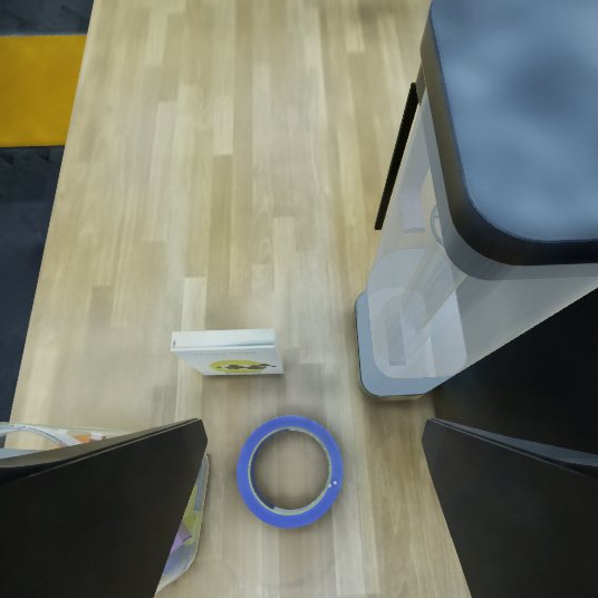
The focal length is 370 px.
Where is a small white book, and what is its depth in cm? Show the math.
Position in the image: (212, 348)
Opposite edges: (175, 353), (280, 350)
Span in the image = sqrt((280 - 175)^2 + (353 - 350)^2) = 105 px
Real span: about 9.1 cm
Distance from the camera = focal length * real span / span in the image = 370 * 9.1 / 105 = 32.1 cm
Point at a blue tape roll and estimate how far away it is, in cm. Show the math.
Position in the image: (327, 441)
Opposite edges: (289, 416), (289, 527)
Span in the image = 527 - 416 = 111 px
Real span: about 10.1 cm
Distance from the camera = focal length * real span / span in the image = 370 * 10.1 / 111 = 33.7 cm
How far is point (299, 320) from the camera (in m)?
0.428
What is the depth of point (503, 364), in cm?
25.1
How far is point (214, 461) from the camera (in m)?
0.379
